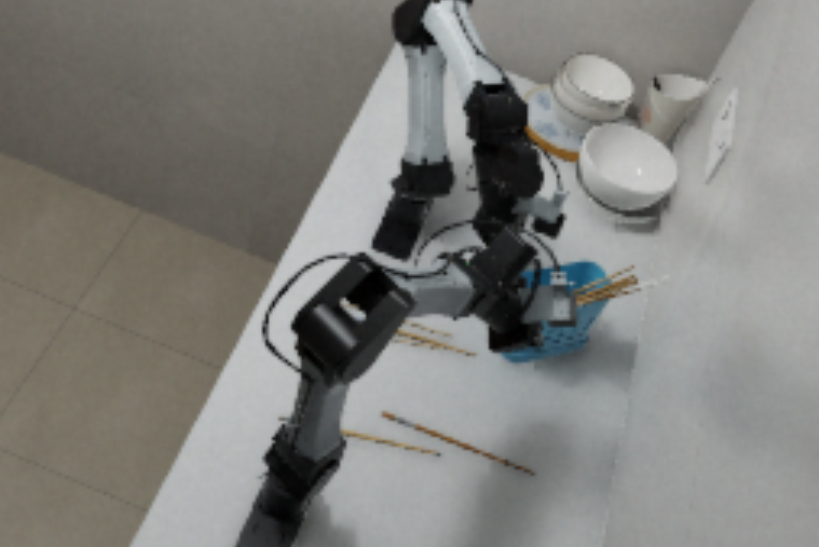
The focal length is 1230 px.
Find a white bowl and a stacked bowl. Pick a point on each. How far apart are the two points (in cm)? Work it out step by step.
White bowl: at (626, 173), depth ≈ 236.5 cm
Stacked bowl: at (610, 82), depth ≈ 243.0 cm
Gap across the image ≈ 17.8 cm
Depth gap = 243.0 - 236.5 = 6.5 cm
Straight-line distance = √(gap across the image² + depth gap²) = √(17.8² + 6.5²) = 18.9 cm
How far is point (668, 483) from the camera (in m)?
1.55
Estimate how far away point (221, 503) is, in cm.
166.7
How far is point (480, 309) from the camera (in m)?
1.62
